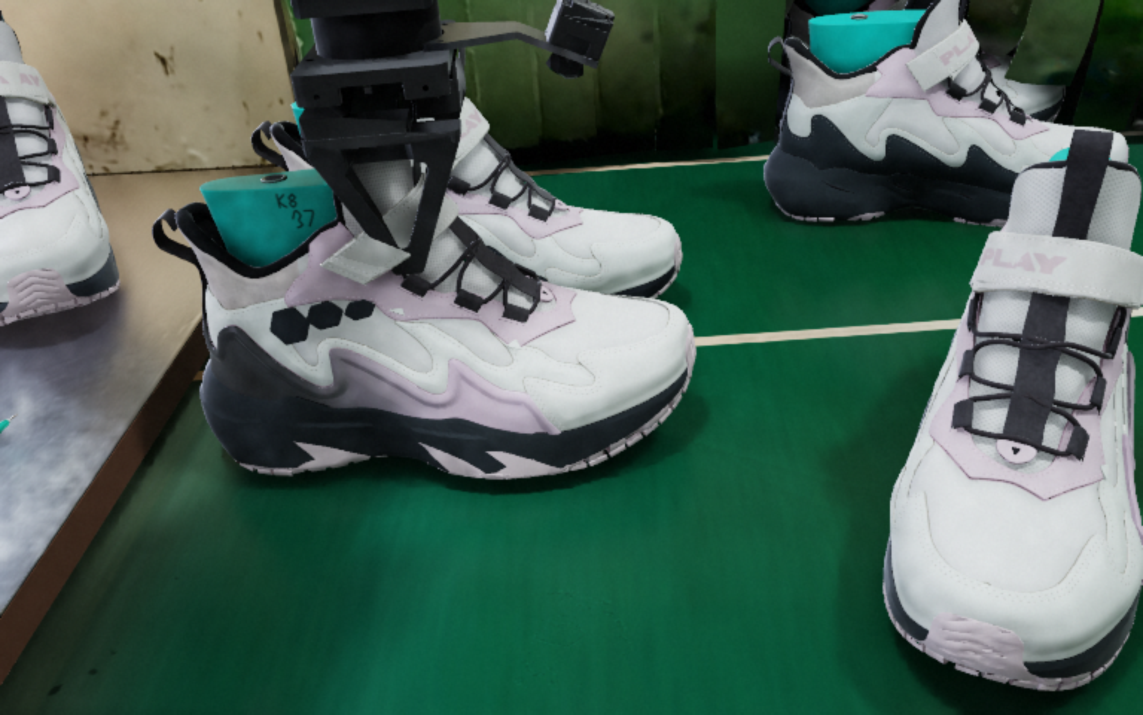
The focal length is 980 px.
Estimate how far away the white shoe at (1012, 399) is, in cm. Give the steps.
Real span ≈ 20.5 cm
Opposite edges: (1012, 188), (1012, 685)
Span in the image = 685 − 188 = 497 px
Depth = focal length × real span / span in the image = 980 × 20.5 / 497 = 40.4 cm
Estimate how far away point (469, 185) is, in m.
0.592
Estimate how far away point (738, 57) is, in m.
0.807
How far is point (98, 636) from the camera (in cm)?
43.0
